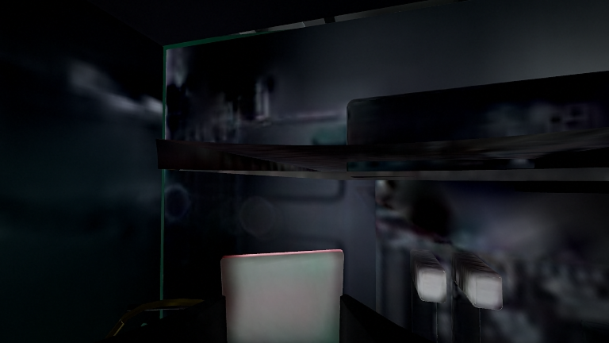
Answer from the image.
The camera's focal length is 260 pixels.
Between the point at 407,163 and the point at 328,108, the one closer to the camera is the point at 407,163.
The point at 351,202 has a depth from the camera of 4.2 inches.
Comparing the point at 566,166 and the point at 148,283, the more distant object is the point at 148,283.
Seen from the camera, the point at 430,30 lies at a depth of 4.0 inches.
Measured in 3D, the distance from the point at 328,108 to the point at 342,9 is 1.6 inches.
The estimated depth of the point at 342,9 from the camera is 4.2 inches.
